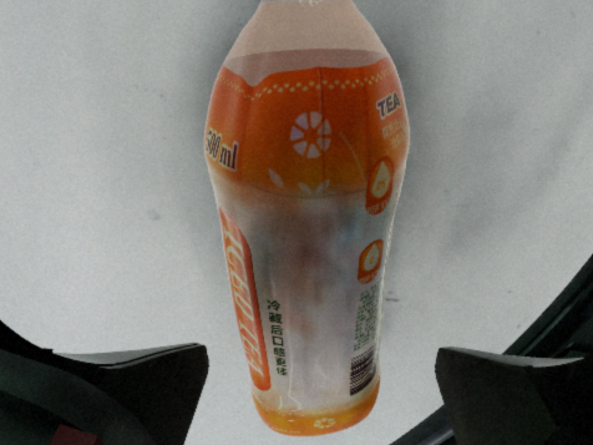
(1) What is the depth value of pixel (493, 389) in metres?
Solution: 0.081
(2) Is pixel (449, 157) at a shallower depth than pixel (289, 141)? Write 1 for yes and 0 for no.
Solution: 0
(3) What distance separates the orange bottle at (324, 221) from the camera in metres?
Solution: 0.093
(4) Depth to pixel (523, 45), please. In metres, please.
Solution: 0.118
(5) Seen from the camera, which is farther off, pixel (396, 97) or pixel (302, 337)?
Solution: pixel (302, 337)
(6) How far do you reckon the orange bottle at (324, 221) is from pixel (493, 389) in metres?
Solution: 0.065
